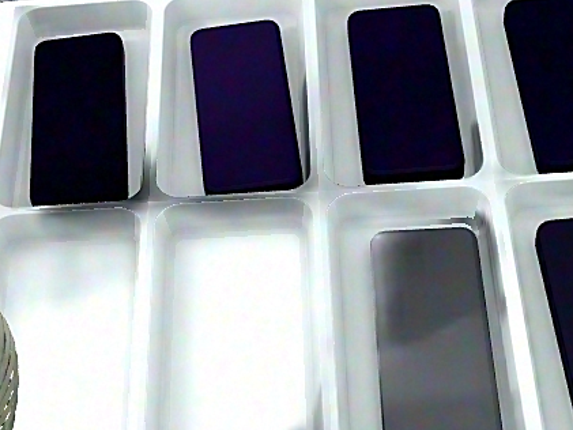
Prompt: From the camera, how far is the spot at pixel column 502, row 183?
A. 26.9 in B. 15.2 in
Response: A.

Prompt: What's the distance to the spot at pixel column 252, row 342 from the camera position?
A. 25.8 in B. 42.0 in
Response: A.

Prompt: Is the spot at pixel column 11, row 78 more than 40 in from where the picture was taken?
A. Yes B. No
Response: B.

